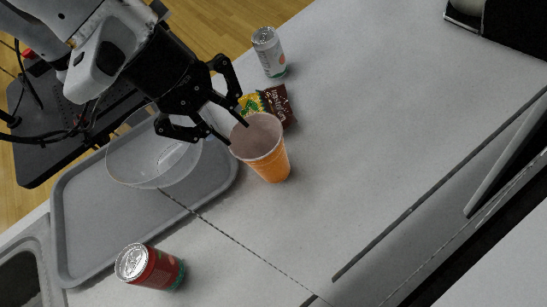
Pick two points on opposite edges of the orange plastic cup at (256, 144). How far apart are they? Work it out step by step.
Physical size ≈ 11.3 cm
Opposite edges: (251, 114), (263, 178)
Apparent size = √((263 - 251)² + (178 - 114)²) = 65 px
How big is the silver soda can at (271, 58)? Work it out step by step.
Physical size ≈ 11.4 cm
Opposite edges: (261, 27), (278, 78)
Apparent size = √((278 - 261)² + (78 - 27)²) = 54 px
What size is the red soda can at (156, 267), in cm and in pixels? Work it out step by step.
Physical size ≈ 10.7 cm
Opposite edges: (117, 259), (183, 274)
Apparent size = √((183 - 117)² + (274 - 259)²) = 68 px
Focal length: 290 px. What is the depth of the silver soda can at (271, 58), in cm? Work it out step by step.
Depth = focal length × physical size / apparent size = 290 × 11.4 / 54 = 61.2 cm
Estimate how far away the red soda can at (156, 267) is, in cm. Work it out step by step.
Depth = focal length × physical size / apparent size = 290 × 10.7 / 68 = 45.6 cm
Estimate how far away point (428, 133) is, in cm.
50.7
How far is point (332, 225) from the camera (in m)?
0.473
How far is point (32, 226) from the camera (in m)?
0.661
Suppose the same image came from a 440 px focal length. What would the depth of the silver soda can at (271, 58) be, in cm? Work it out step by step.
Depth = focal length × physical size / apparent size = 440 × 11.4 / 54 = 92.9 cm
